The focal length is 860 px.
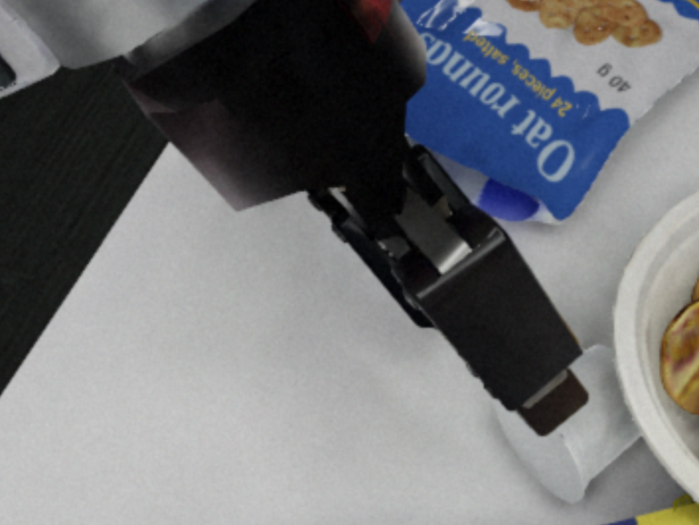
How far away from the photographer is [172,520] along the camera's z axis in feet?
1.19

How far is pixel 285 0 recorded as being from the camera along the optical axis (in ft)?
0.63

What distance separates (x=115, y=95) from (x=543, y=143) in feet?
4.31

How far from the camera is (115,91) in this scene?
5.191 feet

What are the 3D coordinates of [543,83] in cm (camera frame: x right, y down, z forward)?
(9.4, -8.7, 41.2)

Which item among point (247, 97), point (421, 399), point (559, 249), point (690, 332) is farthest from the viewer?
point (559, 249)

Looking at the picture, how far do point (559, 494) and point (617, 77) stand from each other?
200mm

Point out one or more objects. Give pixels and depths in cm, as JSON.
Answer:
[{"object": "blue snack bag", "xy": [575, 62], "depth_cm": 41.4}]

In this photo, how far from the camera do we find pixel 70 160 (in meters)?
1.51

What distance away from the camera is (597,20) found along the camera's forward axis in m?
0.42

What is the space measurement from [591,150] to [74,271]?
3.725 feet

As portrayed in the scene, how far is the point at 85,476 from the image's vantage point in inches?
14.93

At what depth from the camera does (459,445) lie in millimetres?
358

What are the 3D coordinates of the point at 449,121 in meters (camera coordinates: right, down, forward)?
(0.047, -0.067, 0.402)

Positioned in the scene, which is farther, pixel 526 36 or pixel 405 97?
pixel 526 36

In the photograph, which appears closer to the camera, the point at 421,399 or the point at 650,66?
the point at 421,399

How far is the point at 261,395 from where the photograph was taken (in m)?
0.39

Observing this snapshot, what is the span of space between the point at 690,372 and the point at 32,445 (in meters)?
0.28
